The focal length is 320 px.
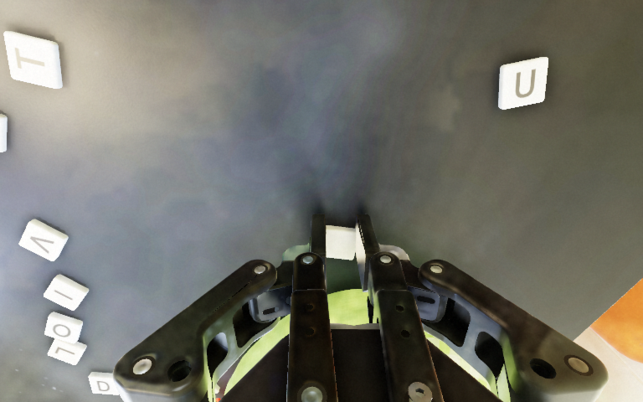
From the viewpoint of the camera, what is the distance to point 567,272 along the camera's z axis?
0.190 m

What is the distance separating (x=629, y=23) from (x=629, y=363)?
45.9 cm

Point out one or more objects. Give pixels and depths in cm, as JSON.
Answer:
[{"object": "white tile", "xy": [32, 239], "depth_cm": 17.1}]

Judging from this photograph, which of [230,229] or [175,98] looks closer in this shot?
[175,98]

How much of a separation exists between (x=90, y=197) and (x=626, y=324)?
45.9 cm

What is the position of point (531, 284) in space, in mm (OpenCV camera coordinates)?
(127, 50, 194)

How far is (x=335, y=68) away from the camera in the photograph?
139 millimetres

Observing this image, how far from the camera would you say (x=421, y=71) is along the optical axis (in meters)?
0.140

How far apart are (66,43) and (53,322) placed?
0.166m

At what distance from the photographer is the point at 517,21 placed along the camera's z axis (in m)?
0.132

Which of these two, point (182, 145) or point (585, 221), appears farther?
point (585, 221)

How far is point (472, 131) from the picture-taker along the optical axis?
0.152 metres

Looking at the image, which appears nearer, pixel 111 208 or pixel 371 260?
pixel 371 260

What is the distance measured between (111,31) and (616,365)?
0.608 m

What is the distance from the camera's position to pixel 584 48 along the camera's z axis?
0.137 metres

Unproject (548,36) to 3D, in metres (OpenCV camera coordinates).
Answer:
(0.095, -0.069, 0.135)

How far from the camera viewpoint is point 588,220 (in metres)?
0.174

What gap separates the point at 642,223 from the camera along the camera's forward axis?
175 mm
